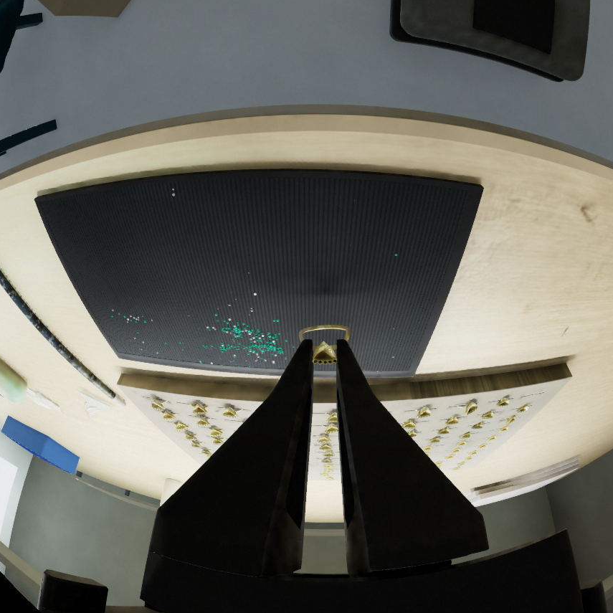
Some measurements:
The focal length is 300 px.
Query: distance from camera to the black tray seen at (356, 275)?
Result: approx. 10.8 cm
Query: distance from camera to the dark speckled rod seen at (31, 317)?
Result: approx. 14.4 cm
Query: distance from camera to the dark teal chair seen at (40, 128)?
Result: approx. 58.5 cm
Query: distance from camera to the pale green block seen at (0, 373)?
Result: approx. 21.2 cm
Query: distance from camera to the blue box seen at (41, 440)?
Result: approx. 47.5 cm
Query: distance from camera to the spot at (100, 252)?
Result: approx. 10.7 cm
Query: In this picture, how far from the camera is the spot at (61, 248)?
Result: approx. 10.6 cm
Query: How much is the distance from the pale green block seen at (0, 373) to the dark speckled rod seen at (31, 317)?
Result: approx. 19.4 cm
